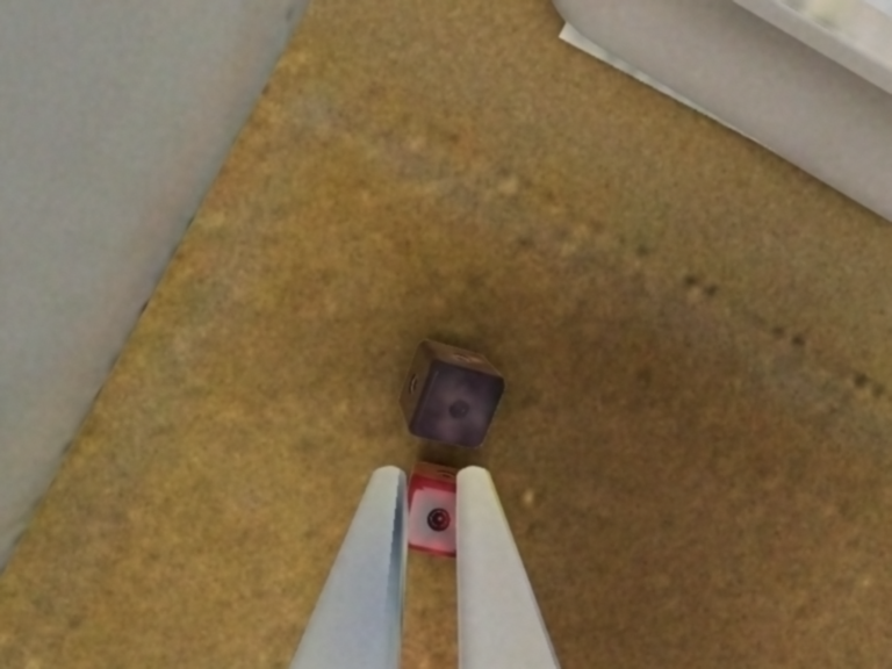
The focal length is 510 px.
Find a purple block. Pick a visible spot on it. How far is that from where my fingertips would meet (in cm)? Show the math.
Where the fingertips would meet: at (432, 494), depth: about 9.2 cm
Purple block: at (452, 395), depth: about 21.5 cm
Ahead = object depth - fingertip depth = 21.5 - 9.2 = 12.3 cm
Right of the fingertips: about 0.5 cm
Down from the fingertips: about -0.3 cm
Straight-line distance = sqrt(ahead^2 + right^2 + down^2) = sqrt(12.3^2 + 0.5^2 + (-0.3)^2) = 12.3 cm
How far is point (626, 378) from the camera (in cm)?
26.2
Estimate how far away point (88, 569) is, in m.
0.261
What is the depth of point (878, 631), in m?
0.264
